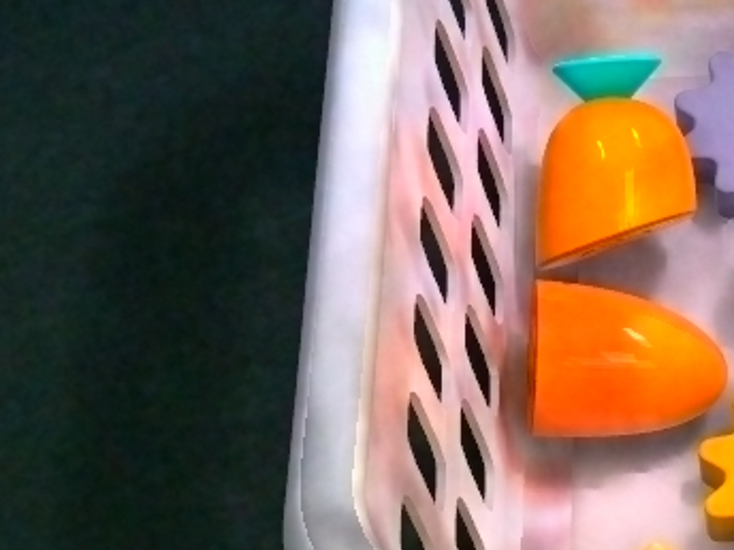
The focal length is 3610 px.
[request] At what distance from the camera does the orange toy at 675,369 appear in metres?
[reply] About 0.766 meters
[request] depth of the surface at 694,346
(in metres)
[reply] About 0.770 meters
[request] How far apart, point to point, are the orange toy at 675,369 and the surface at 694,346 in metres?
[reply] About 0.008 meters
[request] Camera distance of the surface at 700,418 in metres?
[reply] About 0.785 meters
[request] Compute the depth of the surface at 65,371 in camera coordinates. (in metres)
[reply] About 0.827 meters
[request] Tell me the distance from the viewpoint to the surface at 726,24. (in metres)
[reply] About 0.853 meters
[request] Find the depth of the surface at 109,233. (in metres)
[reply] About 0.852 meters
